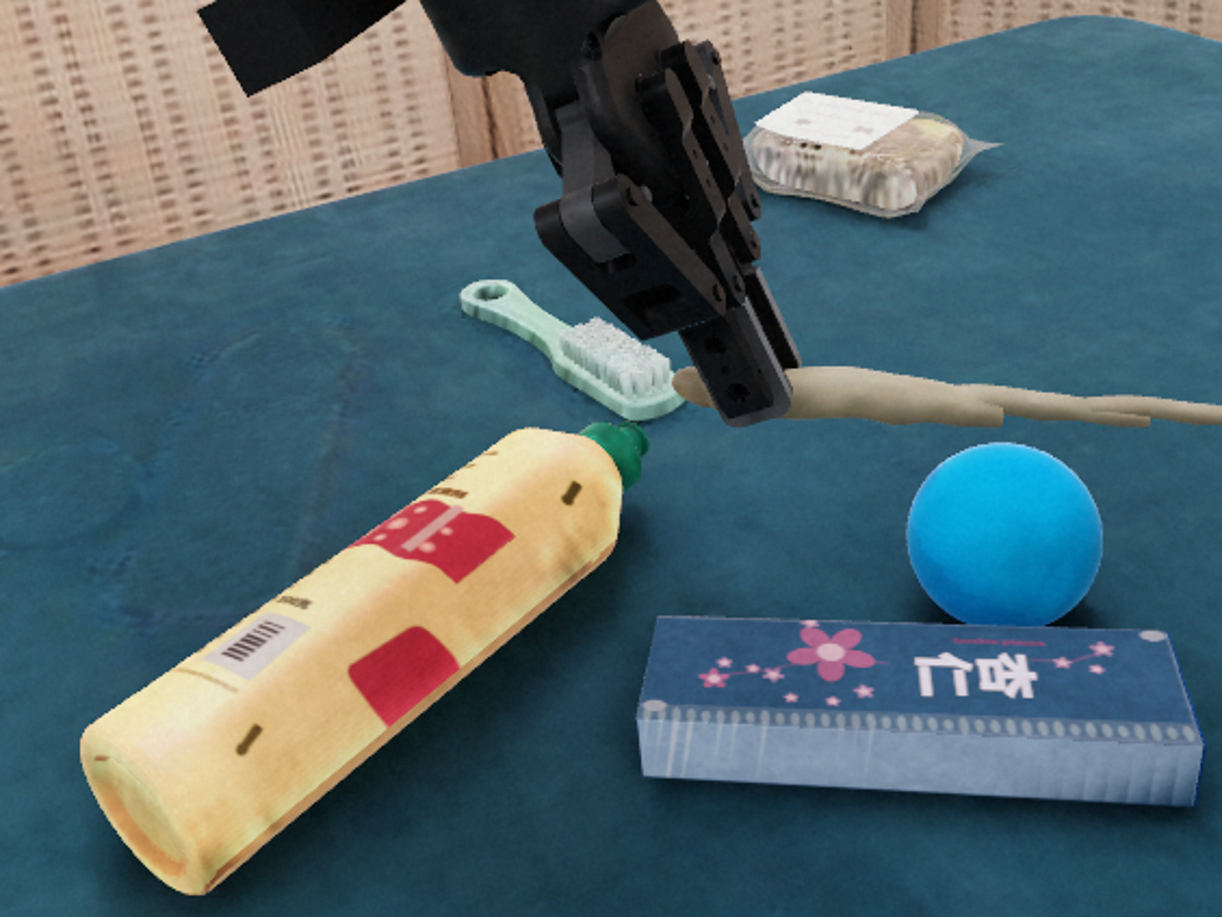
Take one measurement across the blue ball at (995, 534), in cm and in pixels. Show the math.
Actual size ≈ 6.1 cm
Opposite edges: (907, 534), (1102, 534)
Size in pixels = 1102 − 907 = 195 px
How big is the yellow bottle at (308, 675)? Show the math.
Actual size ≈ 19.6 cm
Opposite edges: (119, 834), (589, 440)
Size in pixels = √((589 − 119)² + (834 − 440)²) = 613 px
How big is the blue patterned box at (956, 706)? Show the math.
Actual size ≈ 16.0 cm
Opposite edges: (641, 689), (1197, 720)
Size in pixels = √((1197 − 641)² + (720 − 689)²) = 557 px
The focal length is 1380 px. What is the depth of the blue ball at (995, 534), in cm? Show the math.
Distance from the camera = focal length × actual size ÷ size in pixels = 1380 × 6.1 ÷ 195 = 43.2 cm
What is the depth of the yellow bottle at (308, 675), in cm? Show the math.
Distance from the camera = focal length × actual size ÷ size in pixels = 1380 × 19.6 ÷ 613 = 44.1 cm
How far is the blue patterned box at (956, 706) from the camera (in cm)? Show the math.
Distance from the camera = focal length × actual size ÷ size in pixels = 1380 × 16.0 ÷ 557 = 39.6 cm
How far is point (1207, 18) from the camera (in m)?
1.088
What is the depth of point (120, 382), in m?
0.685
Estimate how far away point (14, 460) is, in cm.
62.8
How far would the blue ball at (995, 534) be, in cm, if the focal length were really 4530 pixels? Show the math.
Distance from the camera = focal length × actual size ÷ size in pixels = 4530 × 6.1 ÷ 195 = 141.7 cm
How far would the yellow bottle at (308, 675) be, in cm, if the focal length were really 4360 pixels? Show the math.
Distance from the camera = focal length × actual size ÷ size in pixels = 4360 × 19.6 ÷ 613 = 139.4 cm
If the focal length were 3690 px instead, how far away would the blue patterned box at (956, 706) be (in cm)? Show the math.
Distance from the camera = focal length × actual size ÷ size in pixels = 3690 × 16.0 ÷ 557 = 106.0 cm
